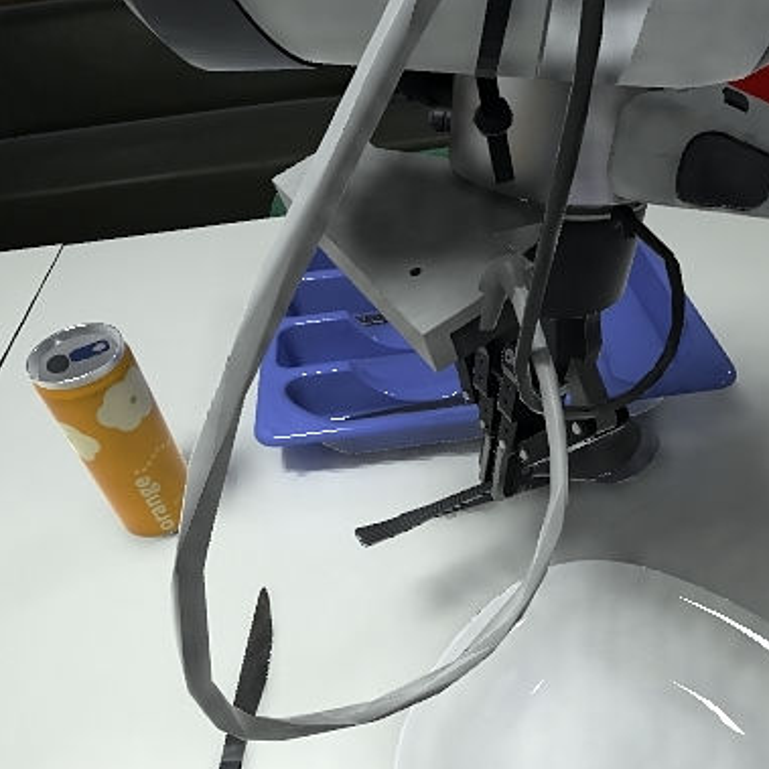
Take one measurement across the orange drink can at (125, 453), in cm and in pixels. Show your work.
Actual span ≈ 15.1 cm
Edge pixels: (63, 329), (165, 533)
Apparent span = √((165 - 63)² + (533 - 329)²) = 228 px
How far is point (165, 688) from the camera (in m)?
0.407
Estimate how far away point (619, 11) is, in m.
0.136
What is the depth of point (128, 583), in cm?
46.3
